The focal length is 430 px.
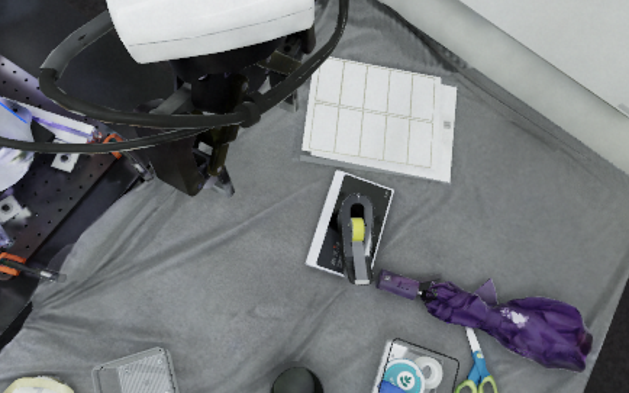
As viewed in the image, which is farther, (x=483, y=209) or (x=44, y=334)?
(x=483, y=209)

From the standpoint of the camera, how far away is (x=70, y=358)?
2.335 feet

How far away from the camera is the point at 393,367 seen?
0.736 m

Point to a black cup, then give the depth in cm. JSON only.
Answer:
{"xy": [306, 390], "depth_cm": 70.9}

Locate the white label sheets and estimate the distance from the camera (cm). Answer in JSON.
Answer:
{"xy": [400, 126], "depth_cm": 88.6}

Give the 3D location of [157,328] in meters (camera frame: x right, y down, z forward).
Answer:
(-0.267, 0.225, 0.737)

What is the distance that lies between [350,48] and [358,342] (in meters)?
0.604

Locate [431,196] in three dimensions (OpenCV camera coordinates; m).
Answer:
(0.239, 0.000, 0.863)

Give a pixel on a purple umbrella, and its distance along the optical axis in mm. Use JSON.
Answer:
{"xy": [557, 337], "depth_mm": 738}

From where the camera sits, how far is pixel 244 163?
0.830 m

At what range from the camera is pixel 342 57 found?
0.915 metres

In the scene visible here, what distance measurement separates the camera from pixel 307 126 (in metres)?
0.860

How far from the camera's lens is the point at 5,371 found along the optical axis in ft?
2.264

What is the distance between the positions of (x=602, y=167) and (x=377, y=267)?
0.572 meters

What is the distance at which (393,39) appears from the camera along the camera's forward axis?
3.092ft

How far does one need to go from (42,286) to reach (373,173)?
2.017 feet

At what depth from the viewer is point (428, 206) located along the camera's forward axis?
85.6 cm

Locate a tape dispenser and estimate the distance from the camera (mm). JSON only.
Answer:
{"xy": [354, 271], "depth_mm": 733}

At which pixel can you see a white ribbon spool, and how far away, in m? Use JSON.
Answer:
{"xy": [54, 392], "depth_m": 0.679}

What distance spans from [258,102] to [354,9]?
2.758 feet

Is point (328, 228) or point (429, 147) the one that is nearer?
point (328, 228)

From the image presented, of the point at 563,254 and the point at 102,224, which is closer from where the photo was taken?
the point at 102,224
